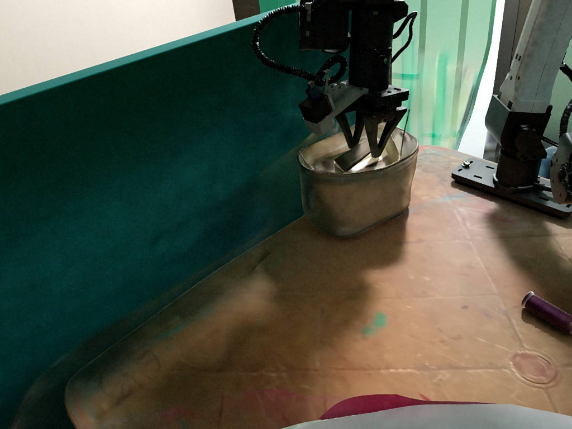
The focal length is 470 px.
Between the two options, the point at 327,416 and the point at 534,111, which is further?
the point at 534,111

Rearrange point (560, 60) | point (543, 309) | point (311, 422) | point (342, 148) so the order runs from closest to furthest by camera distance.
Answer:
1. point (311, 422)
2. point (543, 309)
3. point (560, 60)
4. point (342, 148)

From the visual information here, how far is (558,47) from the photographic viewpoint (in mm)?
629

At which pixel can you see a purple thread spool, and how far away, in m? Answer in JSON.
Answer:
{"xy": [540, 308], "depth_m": 0.559}

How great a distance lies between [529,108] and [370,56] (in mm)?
246

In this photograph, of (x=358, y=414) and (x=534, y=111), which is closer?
(x=358, y=414)

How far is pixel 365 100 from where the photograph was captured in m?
0.65

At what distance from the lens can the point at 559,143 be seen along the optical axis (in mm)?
487

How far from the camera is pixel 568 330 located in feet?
1.76

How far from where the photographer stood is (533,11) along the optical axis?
626 millimetres

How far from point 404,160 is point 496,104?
170 mm

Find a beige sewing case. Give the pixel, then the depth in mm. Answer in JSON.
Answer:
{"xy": [339, 198], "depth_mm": 705}

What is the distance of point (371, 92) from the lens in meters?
0.65

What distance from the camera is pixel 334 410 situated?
398 mm

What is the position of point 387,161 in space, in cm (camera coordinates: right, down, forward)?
(16.0, -8.3, 74.2)

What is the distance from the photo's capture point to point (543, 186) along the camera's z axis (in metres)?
0.74

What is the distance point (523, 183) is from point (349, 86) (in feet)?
1.07

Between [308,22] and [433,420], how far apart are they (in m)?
0.48

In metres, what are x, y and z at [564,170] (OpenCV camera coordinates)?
(0.266, -0.042, 0.449)
